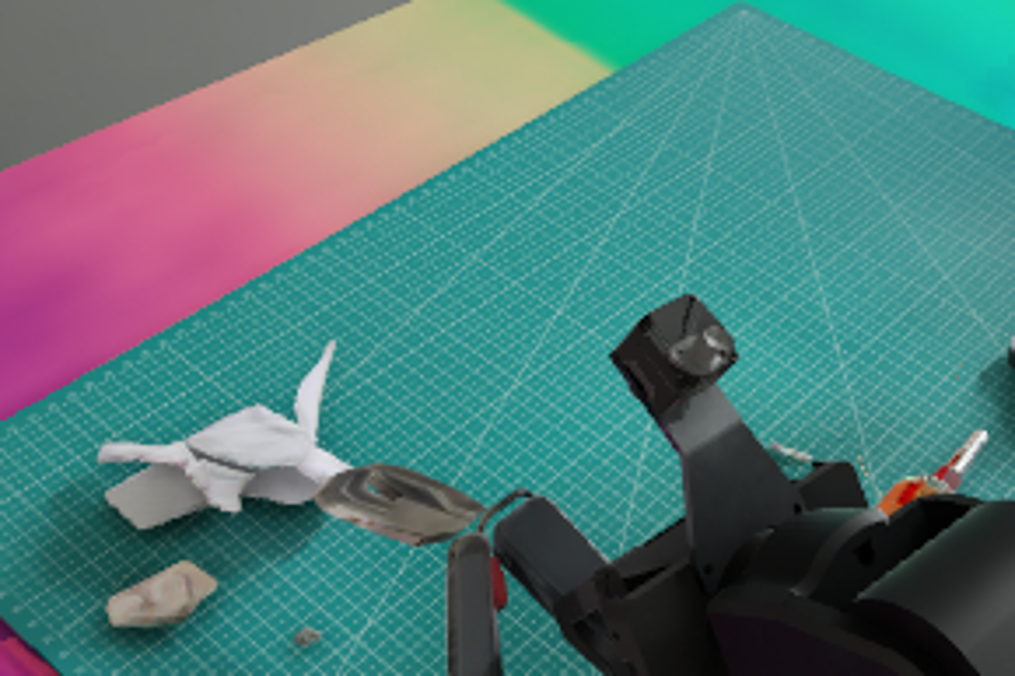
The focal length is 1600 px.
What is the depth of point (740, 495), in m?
0.49
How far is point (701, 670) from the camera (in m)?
0.48
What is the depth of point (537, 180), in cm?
85.6
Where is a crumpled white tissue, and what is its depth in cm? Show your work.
Location: (285, 471)
Edge pixels: (119, 512), (317, 422)
Span in pixels = √((317 − 119)² + (512 − 422)²) = 217 px
Real span ≈ 8.8 cm
Distance from the camera = focal length × real span ÷ span in pixels = 1600 × 8.8 ÷ 217 = 64.9 cm
